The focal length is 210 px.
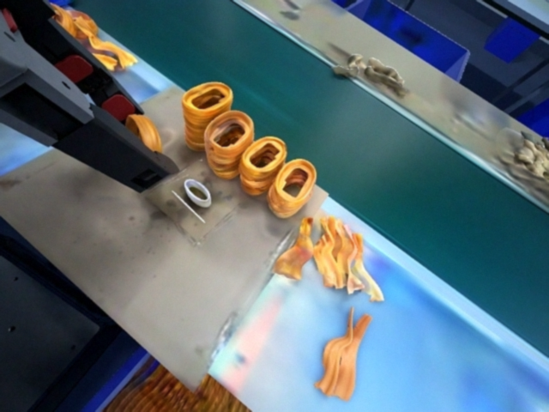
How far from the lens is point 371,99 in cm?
61.1

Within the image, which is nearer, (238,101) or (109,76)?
(109,76)

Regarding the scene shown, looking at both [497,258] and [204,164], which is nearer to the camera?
[204,164]

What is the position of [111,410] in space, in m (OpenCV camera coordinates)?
(-0.323, 0.406, 0.409)

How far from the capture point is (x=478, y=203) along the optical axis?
0.525m

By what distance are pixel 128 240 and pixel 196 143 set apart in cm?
19.8

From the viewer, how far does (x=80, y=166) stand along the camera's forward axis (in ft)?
1.119

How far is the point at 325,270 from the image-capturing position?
1.153 ft

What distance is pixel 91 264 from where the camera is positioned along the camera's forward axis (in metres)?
0.290

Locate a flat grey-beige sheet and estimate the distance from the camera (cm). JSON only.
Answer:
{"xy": [153, 261], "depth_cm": 30.8}

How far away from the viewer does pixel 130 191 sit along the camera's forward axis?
0.343 metres

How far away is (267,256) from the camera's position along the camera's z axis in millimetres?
349

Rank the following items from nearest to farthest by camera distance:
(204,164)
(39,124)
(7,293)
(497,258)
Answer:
(39,124)
(204,164)
(497,258)
(7,293)

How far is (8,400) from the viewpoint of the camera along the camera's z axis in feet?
1.482

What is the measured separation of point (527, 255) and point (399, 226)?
344 millimetres

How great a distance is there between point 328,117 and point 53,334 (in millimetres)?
881

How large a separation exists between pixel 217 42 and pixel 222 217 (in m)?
0.511

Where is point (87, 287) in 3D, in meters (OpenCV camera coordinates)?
(-0.254, 0.110, 0.278)
